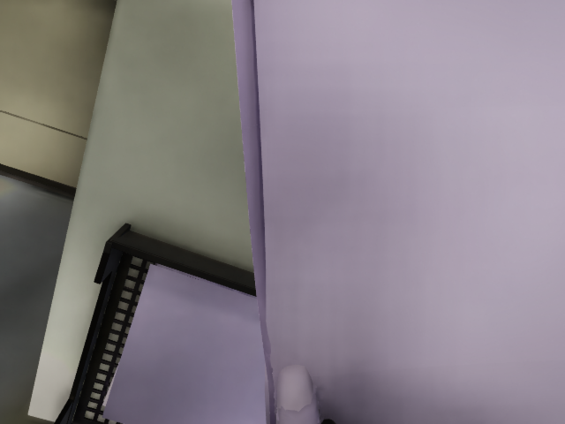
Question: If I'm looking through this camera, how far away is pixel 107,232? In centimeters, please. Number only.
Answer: 48.1

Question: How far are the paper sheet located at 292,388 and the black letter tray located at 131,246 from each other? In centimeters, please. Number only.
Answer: 36.6

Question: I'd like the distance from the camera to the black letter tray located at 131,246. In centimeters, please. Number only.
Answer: 43.0

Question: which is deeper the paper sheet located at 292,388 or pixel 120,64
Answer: pixel 120,64

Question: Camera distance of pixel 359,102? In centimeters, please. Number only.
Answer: 8.6

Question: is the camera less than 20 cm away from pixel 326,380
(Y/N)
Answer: Y.

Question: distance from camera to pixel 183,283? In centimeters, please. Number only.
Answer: 49.2

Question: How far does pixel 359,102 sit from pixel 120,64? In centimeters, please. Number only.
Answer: 39.9

